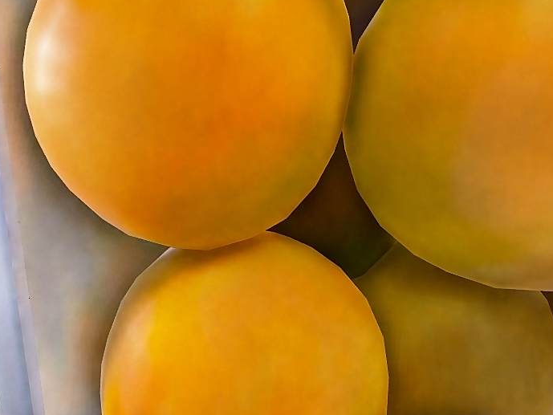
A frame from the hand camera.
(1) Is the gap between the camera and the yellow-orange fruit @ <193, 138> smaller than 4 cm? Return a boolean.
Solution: false
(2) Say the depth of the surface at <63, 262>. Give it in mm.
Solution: 102 mm
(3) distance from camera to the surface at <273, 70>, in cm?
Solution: 6.6 cm
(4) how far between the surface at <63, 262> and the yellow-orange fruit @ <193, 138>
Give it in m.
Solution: 0.055 m
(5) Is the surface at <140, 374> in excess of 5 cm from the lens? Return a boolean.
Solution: true
